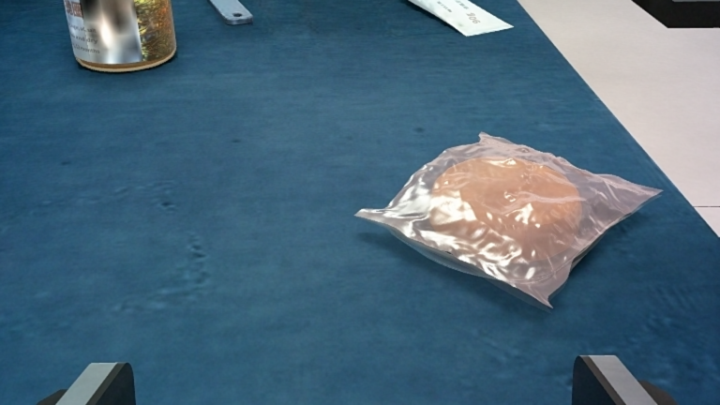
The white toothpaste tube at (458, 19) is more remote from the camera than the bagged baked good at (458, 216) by 32.8 centimetres.
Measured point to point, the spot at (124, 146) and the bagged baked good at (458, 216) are 22.8 centimetres apart.
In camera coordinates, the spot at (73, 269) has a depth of 34.8 centimetres.
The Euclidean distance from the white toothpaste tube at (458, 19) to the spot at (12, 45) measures 38.5 centimetres.
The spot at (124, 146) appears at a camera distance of 46.0 centimetres.
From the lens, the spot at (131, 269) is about 34.8 centimetres away.
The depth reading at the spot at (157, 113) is 50.3 centimetres.
